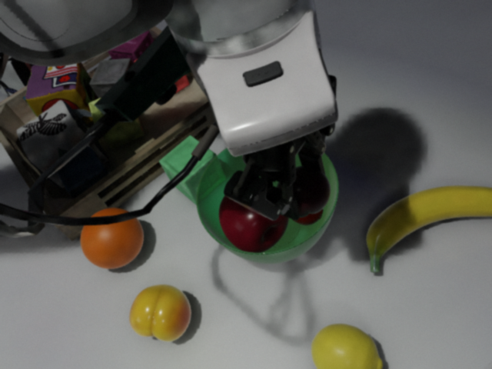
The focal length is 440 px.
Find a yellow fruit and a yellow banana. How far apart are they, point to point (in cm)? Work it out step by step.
Yellow fruit: at (149, 316), depth ≈ 44.1 cm
Yellow banana: at (455, 198), depth ≈ 46.7 cm
Offset across the image ≈ 33.6 cm
Depth offset = 46.7 - 44.1 = 2.6 cm
Distance = √(offset across the image² + depth offset²) = √(33.6² + 2.6²) = 33.7 cm
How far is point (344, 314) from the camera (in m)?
0.46
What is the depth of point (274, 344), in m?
0.46
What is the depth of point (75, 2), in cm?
20.0
